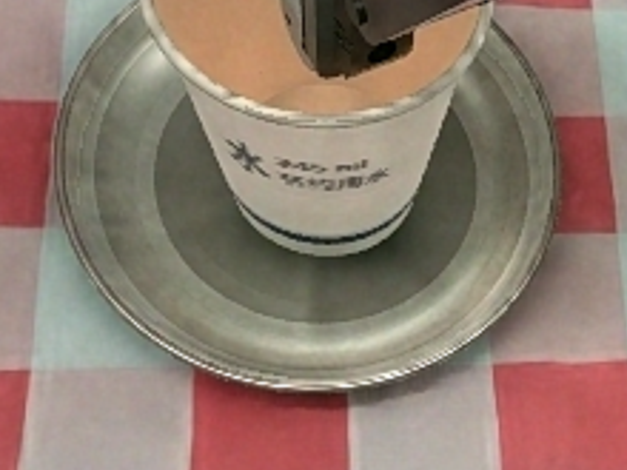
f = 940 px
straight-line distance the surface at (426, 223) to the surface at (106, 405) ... 4 inches
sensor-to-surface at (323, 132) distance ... 8 inches
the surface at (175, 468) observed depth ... 10 inches
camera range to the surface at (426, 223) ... 11 inches
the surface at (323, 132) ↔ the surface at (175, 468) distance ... 4 inches
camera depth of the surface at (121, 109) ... 11 inches
